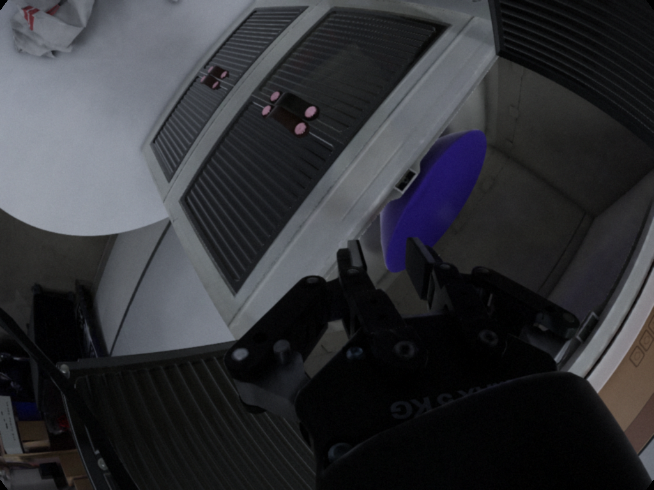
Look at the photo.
Before approaching the cabinet tier near 287,147, the arm must first move 7.4 centimetres to the left and 5.6 centimetres up.
For the fingers to line up with the surface at 617,139, the hand should shift 30.3 centimetres to the right.
Depth aside, aligning with the surface at 391,7 needs a move of 5.8 centimetres to the right and 25.7 centimetres up.
The surface at 442,81 is positioned to the gripper's right.
In camera coordinates, the cabinet tier near 287,147 has a depth of 29.8 centimetres.
